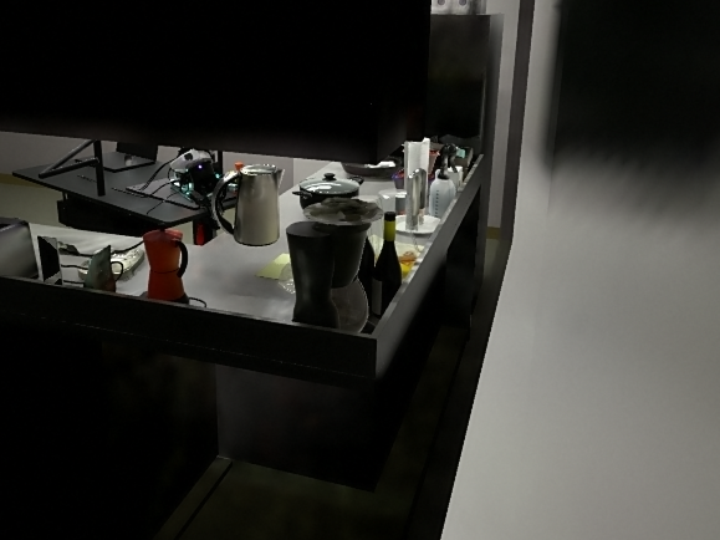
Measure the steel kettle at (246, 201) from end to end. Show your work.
True size ~ 24.9 cm
Opposite edges: (243, 245), (249, 164)
Size in the image = sqrt((249 - 243)**2 + (245 - 164)**2) = 81 px
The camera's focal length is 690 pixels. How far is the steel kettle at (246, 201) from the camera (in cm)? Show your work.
Depth = focal length * true size / size in the image = 690 * 24.9 / 81 = 212.1 cm
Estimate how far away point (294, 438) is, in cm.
245.5
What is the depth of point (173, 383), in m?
2.204
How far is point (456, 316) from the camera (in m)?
3.694
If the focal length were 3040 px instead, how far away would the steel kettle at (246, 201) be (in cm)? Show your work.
Depth = focal length * true size / size in the image = 3040 * 24.9 / 81 = 934.5 cm
